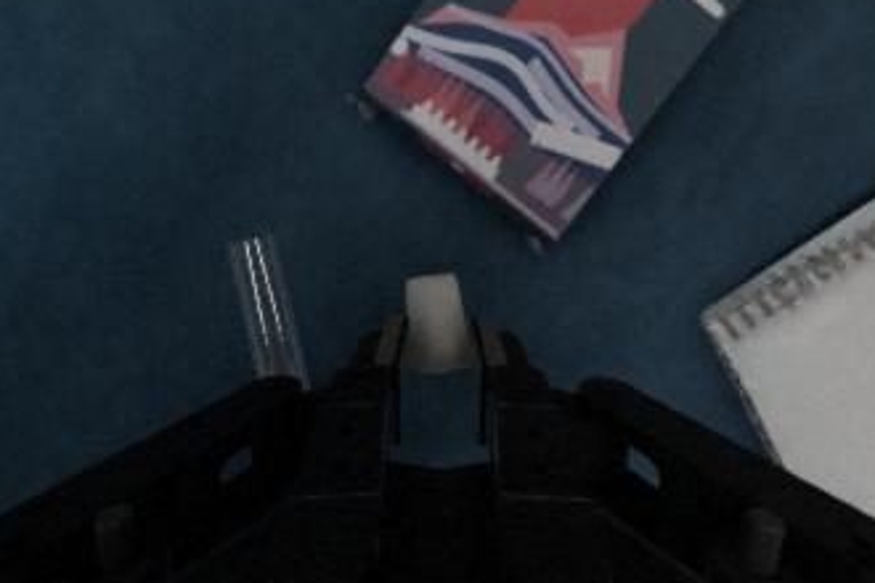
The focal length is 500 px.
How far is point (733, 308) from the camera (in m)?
0.22
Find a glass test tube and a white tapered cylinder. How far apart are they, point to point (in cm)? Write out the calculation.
Glass test tube: at (250, 268), depth ≈ 19.8 cm
White tapered cylinder: at (433, 316), depth ≈ 14.6 cm
Difference across the image ≈ 7.4 cm
Depth difference = 19.8 − 14.6 = 5.2 cm
Straight-line distance = √(difference across the image² + depth difference²) = √(7.4² + 5.2²) = 9.0 cm
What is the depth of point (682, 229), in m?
0.22
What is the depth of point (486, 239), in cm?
21.6
